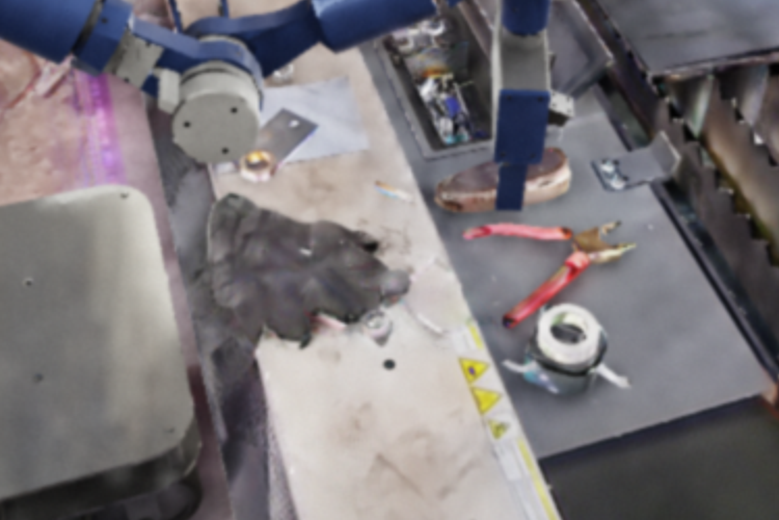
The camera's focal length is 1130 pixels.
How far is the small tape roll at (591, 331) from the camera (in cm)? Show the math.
Actual size: about 5.8 cm
Edges: (538, 333), (600, 333)
Size in the image = 600 - 538 = 62 px
Distance = focal length * actual size / size in the image = 1130 * 5.8 / 62 = 105.7 cm
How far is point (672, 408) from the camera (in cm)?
106.4
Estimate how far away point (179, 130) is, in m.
0.80
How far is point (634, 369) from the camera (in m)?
1.09
